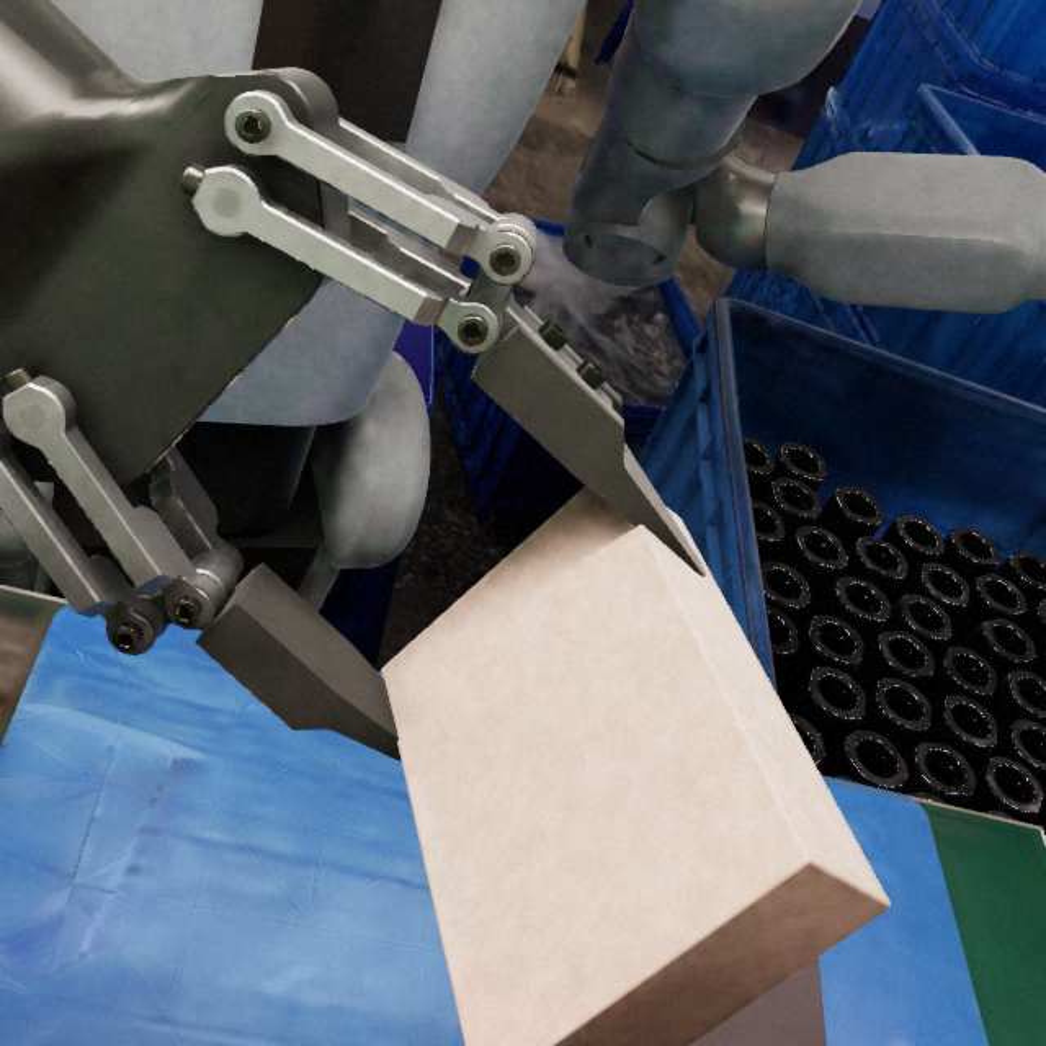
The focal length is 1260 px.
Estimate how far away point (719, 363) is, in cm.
103.7
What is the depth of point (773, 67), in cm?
63.9
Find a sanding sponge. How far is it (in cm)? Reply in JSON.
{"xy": [531, 729], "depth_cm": 22.6}
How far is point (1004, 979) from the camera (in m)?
0.66
